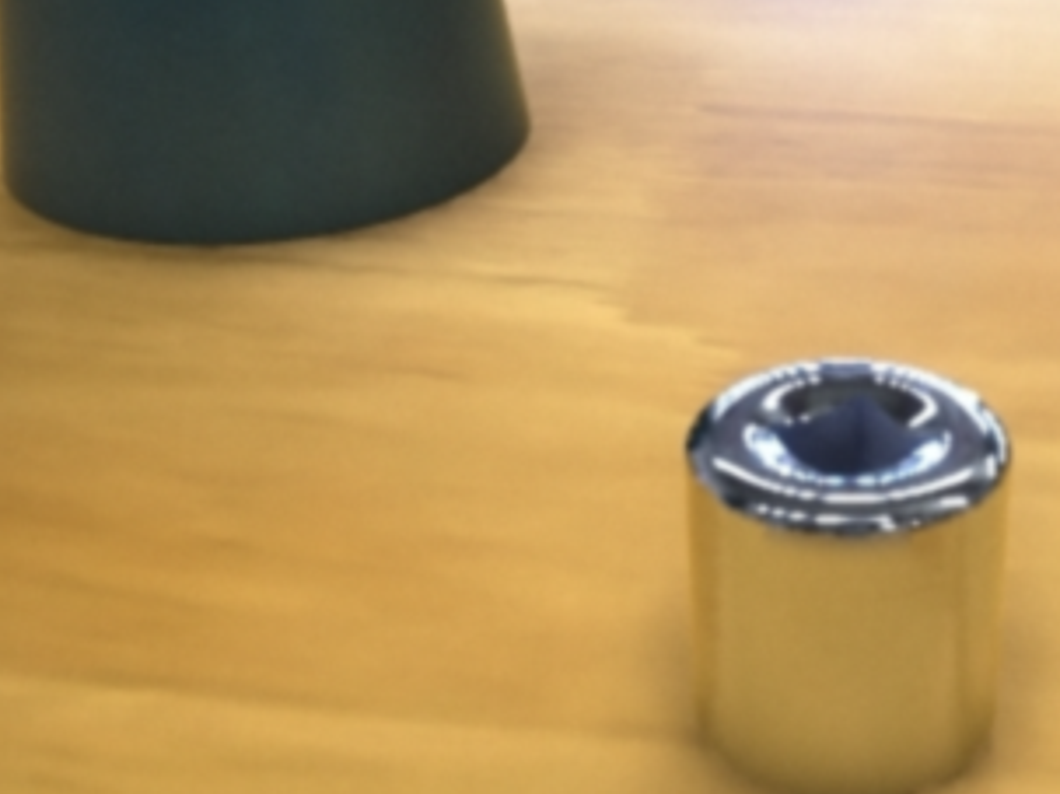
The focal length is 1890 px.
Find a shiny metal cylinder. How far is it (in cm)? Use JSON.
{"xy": [823, 645], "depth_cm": 14.9}
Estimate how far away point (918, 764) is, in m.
0.157
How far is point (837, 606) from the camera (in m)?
0.147
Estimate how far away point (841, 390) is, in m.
0.162
